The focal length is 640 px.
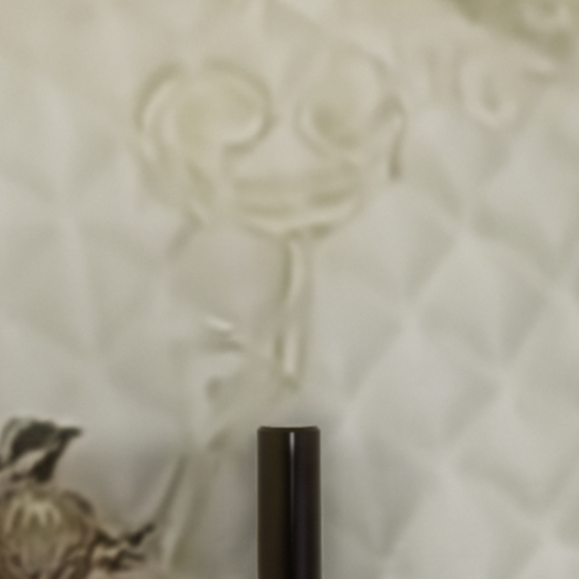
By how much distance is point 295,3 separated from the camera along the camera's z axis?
0.187m

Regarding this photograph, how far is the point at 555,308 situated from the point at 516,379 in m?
0.022

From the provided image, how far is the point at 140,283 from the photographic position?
0.573 ft

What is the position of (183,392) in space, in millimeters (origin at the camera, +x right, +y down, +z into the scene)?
(-28, 28, 170)

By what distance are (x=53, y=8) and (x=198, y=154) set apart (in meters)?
0.061

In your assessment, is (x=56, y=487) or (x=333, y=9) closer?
(x=56, y=487)

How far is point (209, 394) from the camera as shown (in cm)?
17.0

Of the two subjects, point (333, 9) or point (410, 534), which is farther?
point (333, 9)

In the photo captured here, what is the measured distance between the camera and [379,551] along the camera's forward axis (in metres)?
0.165

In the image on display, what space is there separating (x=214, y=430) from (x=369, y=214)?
0.237 feet

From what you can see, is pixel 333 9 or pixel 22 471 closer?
pixel 22 471

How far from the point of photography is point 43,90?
0.183 meters

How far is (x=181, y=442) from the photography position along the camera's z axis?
168 millimetres

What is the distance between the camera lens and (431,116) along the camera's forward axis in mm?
183

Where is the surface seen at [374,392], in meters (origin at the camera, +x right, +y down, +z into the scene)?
(0.022, 0.027, 0.171)

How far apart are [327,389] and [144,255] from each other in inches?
2.43

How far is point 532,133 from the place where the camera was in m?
0.182
